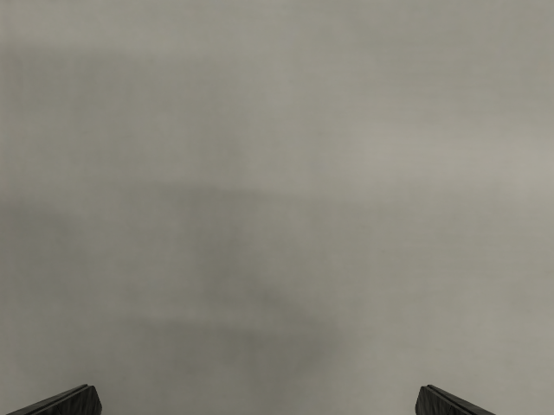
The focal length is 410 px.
Prompt: Depth of the spot at pixel <82, 411> from the viewer?
Response: around 4.3 inches

Prompt: Checking: how far is the spot at pixel <78, 399> from the spot at pixel <455, 399>?
Response: around 3.7 inches

Prompt: From where this photo was taken, how far away is the spot at pixel <455, 399>?
Response: around 3.8 inches

Prompt: What distance is the spot at pixel <90, 411> from the camera at?
Response: around 4.4 inches

Prompt: please estimate depth for the spot at pixel <421, 410>
Response: around 4.5 inches

Prompt: Estimate how far from the lens the spot at pixel <78, 399> is.
Response: around 4.2 inches

